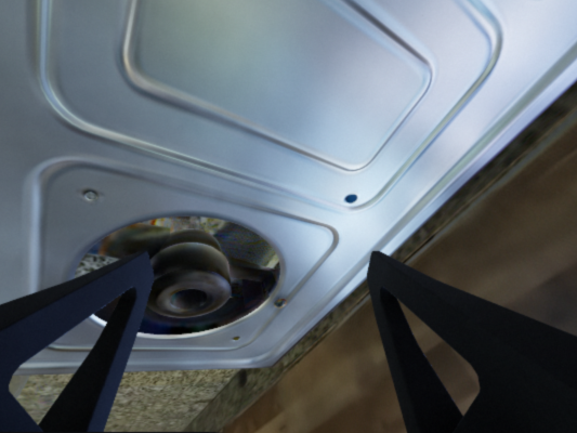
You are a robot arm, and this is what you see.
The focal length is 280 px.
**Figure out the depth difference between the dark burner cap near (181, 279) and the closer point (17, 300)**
5.6 inches

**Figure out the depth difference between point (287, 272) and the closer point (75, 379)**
6.5 inches

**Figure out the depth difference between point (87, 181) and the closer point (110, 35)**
1.5 inches

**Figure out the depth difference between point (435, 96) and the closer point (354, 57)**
1.1 inches

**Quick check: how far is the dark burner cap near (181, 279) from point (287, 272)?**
3.5 inches

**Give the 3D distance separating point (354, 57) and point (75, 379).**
6.7 inches

